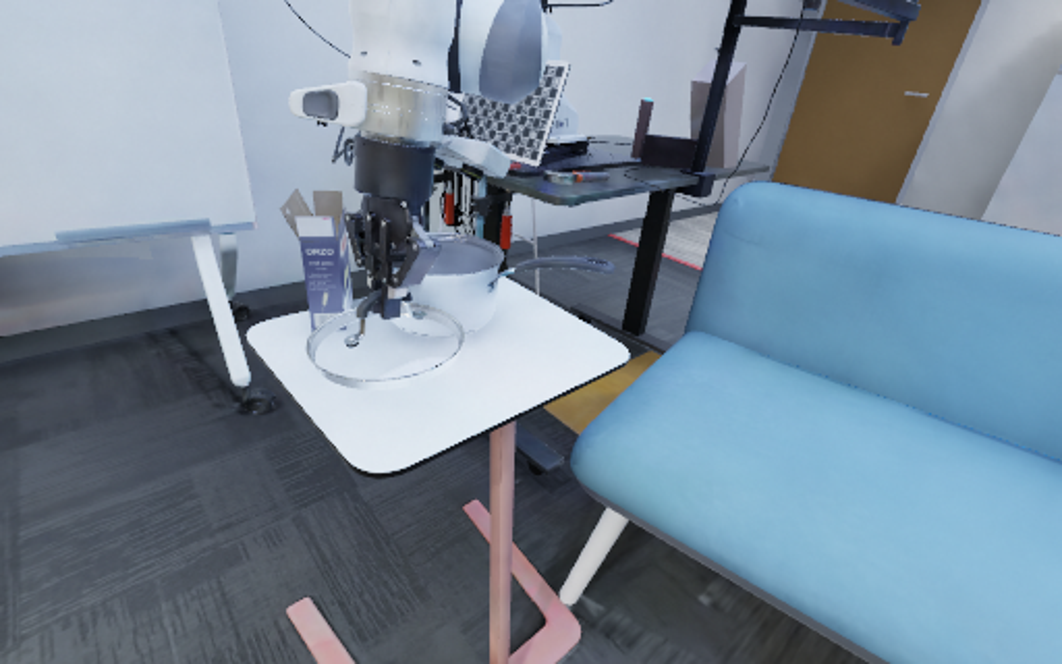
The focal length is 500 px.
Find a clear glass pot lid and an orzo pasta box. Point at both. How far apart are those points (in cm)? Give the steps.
Clear glass pot lid: at (393, 357), depth ~ 49.7 cm
Orzo pasta box: at (330, 281), depth ~ 63.8 cm
Offset in the image plane ~ 15.0 cm
Depth offset = 63.8 - 49.7 = 14.1 cm
Straight-line distance = sqrt(offset in the image plane**2 + depth offset**2) = sqrt(15.0**2 + 14.1**2) = 20.6 cm
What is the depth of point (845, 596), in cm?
61.8
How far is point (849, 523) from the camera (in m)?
0.67
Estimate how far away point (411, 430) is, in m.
0.51
